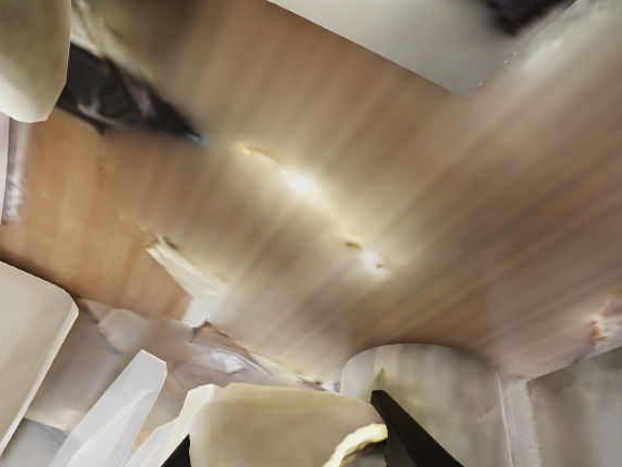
**Question:** How far is point x=409, y=430 located from the translucent strip at x=117, y=408? (Unit: cm) Roughly is fine.
**Answer:** about 12 cm

**Question:** Work out how far the translucent strip at x=117, y=408 is from the camera's viewpoint. (Unit: cm) Roughly is fine.
**Answer:** about 15 cm

**Question:** Guess how far point x=409, y=430 is from the lens. (Unit: cm) Roughly is fine.
**Answer:** about 8 cm

**Question:** Length of the straight line joining point x=255, y=441 and point x=286, y=403? (Unit: cm) Roughly is fine.
**Answer:** about 2 cm

**Question:** Can you tell how far point x=430, y=416 is from the camera? (Unit: cm) Roughly is fine.
**Answer:** about 14 cm

